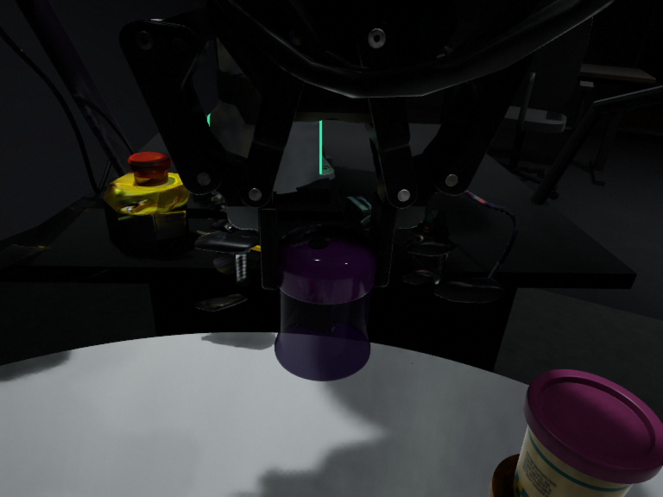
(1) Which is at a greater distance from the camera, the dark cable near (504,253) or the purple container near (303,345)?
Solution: The dark cable
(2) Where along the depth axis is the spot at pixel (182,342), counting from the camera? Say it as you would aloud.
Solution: Forty-six centimetres
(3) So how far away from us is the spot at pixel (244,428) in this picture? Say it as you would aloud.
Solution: Thirty-seven centimetres
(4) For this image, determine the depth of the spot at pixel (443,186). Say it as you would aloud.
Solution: Eighteen centimetres
